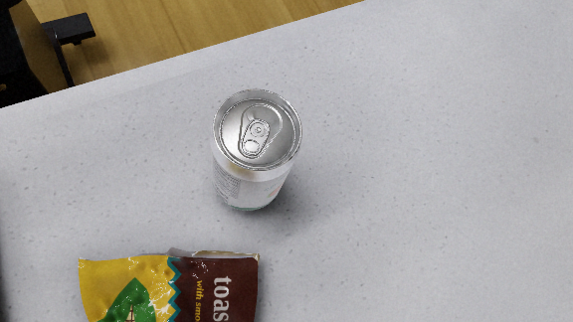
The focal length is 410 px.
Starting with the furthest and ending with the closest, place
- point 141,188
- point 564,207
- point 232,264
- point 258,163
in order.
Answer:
point 564,207 > point 141,188 > point 232,264 > point 258,163

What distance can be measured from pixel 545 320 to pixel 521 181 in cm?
12.4

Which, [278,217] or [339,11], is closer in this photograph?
[278,217]

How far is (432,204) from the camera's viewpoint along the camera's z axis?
362 millimetres

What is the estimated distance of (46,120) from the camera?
0.332 meters

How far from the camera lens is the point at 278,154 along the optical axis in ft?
0.805

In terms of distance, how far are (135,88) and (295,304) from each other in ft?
0.735

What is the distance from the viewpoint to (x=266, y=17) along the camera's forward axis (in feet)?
4.706

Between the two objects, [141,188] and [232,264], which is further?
[141,188]

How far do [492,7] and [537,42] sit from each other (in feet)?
0.207

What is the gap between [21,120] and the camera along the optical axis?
1.080 feet

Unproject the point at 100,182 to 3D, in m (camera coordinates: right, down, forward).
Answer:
(-0.145, 0.017, 0.323)

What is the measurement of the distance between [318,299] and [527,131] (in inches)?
10.74

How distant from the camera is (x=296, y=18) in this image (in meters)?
1.455

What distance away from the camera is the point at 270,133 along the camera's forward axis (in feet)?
0.816

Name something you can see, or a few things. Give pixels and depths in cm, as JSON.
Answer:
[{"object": "silver soda can", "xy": [255, 126], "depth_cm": 24.8}]

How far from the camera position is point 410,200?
1.181 feet

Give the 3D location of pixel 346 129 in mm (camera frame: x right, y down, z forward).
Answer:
(56, -29, 374)
